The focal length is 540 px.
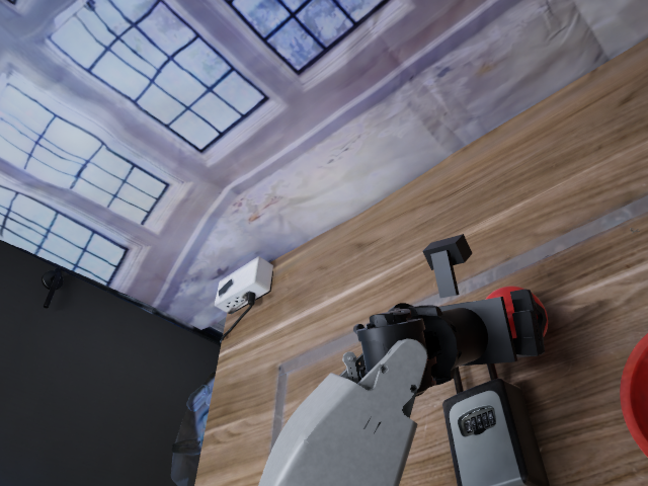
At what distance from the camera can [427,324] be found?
0.524m

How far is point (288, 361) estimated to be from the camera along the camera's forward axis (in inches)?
38.56

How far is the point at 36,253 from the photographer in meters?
1.175

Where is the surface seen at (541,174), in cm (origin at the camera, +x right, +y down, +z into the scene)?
(31.4, -9.9, 77.6)

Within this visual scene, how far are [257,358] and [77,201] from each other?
0.466 metres

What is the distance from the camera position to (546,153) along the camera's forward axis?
0.790 m

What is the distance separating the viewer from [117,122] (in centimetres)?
88.1

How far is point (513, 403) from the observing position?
0.602 m

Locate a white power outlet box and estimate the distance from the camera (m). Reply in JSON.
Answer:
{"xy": [230, 302], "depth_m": 1.176}

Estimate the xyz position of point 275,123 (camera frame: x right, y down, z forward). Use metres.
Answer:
(-0.079, -0.196, 0.879)

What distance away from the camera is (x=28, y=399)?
198.3 cm

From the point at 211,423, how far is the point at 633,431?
0.784 meters

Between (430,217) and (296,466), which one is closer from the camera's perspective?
(296,466)

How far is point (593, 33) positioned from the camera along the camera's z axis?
2.512 feet

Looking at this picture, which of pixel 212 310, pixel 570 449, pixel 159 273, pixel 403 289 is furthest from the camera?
pixel 212 310

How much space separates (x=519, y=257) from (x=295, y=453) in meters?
0.451

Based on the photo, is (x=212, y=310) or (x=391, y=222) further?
(x=212, y=310)

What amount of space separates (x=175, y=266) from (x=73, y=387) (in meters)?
1.241
